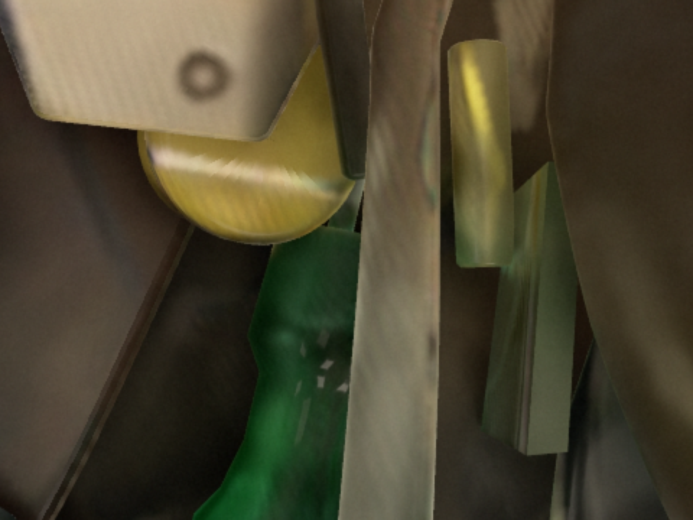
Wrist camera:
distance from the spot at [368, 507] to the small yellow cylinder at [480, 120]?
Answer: about 7.7cm
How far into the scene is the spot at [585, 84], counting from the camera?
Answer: about 11.2cm
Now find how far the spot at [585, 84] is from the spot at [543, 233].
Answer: about 2.5cm
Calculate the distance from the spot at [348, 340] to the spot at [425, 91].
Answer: about 4.2cm
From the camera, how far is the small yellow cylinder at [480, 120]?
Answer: about 14.7cm
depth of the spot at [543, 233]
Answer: about 12.7cm
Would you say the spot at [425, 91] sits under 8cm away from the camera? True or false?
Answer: false
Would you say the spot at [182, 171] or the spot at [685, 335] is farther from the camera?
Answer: the spot at [182, 171]
